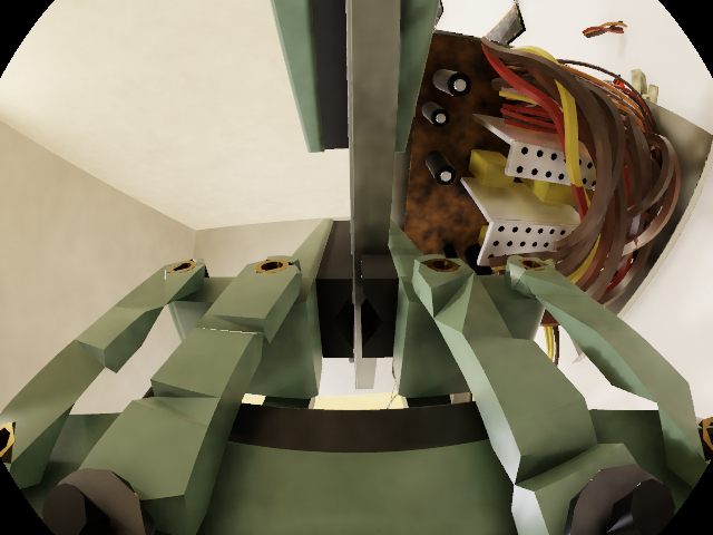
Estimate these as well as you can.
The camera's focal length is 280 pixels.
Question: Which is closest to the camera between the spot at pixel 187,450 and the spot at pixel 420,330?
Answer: The spot at pixel 187,450

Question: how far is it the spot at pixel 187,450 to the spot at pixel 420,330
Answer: ~40 mm

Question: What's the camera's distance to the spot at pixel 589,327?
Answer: ~28 mm

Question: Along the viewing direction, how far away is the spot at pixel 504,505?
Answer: ~14 mm

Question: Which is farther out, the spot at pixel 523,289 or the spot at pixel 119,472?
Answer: The spot at pixel 523,289

